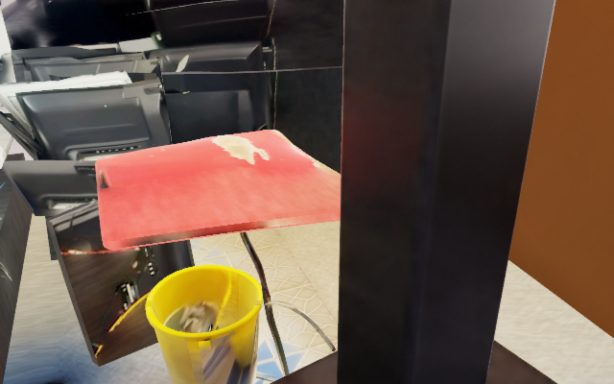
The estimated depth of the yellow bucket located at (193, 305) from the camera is 59.6 inches.
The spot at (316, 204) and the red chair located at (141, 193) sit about 11.6 inches from each other.
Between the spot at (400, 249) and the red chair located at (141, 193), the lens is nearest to the spot at (400, 249).
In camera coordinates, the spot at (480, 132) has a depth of 21.7 inches.
